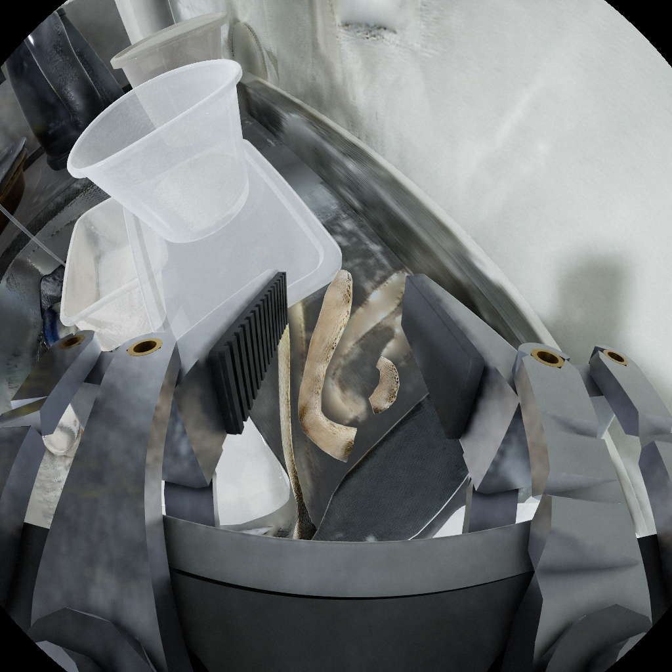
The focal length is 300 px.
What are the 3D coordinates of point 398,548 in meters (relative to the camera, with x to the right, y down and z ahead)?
(0.005, 0.017, 0.019)

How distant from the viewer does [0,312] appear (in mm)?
210

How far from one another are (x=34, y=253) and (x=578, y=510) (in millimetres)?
506

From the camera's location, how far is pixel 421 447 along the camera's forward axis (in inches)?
5.24

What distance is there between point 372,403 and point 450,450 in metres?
0.047

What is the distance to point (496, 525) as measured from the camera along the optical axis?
39 millimetres

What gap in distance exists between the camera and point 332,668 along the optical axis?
1.0 centimetres

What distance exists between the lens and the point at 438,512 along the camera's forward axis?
0.123 metres

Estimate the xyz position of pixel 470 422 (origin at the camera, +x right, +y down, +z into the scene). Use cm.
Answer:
(2.7, 1.7, 5.3)

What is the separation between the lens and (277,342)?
9.6 centimetres

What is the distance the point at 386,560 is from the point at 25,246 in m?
0.487

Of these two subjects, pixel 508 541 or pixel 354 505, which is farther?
pixel 354 505

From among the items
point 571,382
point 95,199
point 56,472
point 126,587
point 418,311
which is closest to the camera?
point 126,587

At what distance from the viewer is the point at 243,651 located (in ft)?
0.035

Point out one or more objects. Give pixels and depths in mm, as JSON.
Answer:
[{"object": "light brown curved strips", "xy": [333, 310], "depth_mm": 150}, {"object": "translucent plastic tub", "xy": [174, 135], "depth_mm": 98}]

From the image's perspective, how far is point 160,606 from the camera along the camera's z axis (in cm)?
1.0

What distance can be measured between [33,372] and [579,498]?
0.071 metres

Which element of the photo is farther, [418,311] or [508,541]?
[418,311]
